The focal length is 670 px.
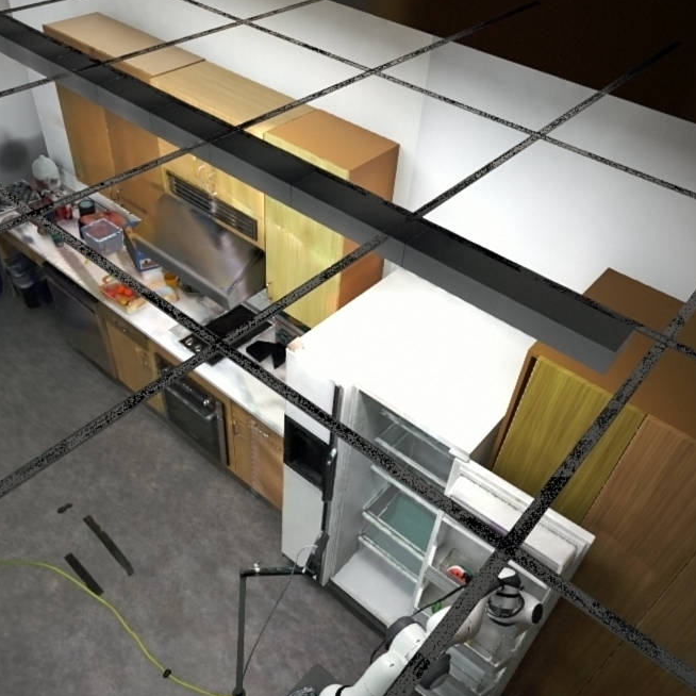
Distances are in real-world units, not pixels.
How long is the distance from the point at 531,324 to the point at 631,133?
46.61 inches

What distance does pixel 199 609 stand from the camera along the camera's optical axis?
3660 millimetres

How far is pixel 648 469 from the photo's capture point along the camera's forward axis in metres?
2.058

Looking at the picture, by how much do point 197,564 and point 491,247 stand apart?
2.446 meters

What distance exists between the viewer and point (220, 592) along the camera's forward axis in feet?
12.267

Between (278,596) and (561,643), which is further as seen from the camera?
(278,596)

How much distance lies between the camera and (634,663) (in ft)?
8.387

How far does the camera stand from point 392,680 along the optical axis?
192.6 cm

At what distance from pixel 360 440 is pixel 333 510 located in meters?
2.189

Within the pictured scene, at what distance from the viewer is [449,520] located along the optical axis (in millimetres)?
2404

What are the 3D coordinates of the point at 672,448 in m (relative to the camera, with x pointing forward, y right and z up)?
(1.965, 0.939, -0.292)

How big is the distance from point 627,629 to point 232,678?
2995 millimetres

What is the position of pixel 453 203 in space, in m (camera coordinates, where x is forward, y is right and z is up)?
(2.822, 0.442, 0.602)

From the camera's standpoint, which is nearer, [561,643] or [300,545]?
[561,643]

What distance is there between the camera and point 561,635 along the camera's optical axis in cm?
277.2

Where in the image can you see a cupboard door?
(249, 457)

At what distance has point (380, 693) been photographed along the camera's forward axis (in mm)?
1937

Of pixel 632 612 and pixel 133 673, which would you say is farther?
pixel 133 673
